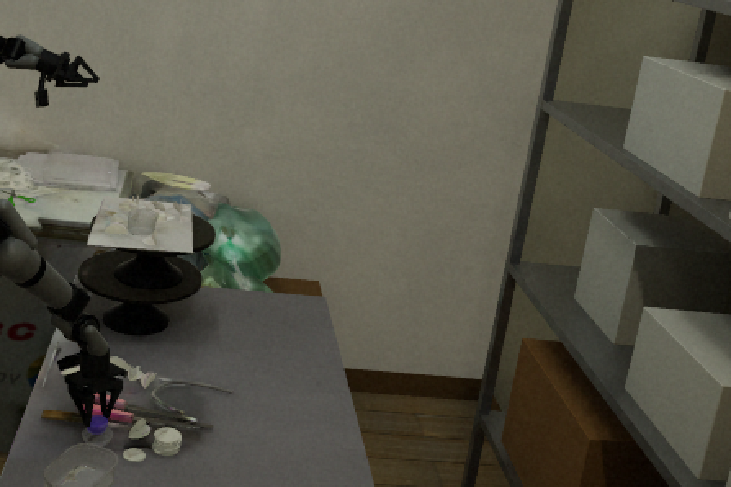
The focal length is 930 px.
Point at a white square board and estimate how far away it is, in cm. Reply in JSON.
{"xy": [167, 232], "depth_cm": 223.8}
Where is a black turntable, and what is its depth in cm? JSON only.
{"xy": [94, 277], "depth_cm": 225.9}
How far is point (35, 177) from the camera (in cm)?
311.5
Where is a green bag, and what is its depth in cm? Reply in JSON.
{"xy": [255, 254], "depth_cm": 304.4}
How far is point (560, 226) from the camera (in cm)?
322.4
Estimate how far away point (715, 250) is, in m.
2.05
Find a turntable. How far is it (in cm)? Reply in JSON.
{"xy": [149, 277], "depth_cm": 225.0}
